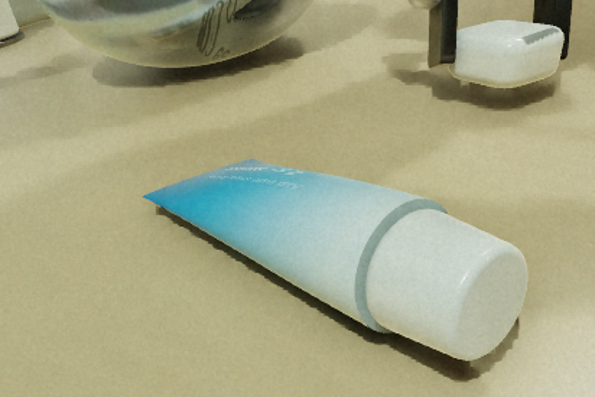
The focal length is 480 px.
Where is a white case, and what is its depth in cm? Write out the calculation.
Pixel: (501, 67)
Edge pixels: (456, 48), (559, 60)
Size in the image = √((559 − 456)² + (60 − 48)²) = 104 px
True size ≈ 4.4 cm
Distance from the camera = focal length × true size / size in the image = 480 × 4.4 / 104 = 20.3 cm
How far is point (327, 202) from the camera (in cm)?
11.3
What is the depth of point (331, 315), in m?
0.126
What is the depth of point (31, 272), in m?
0.163
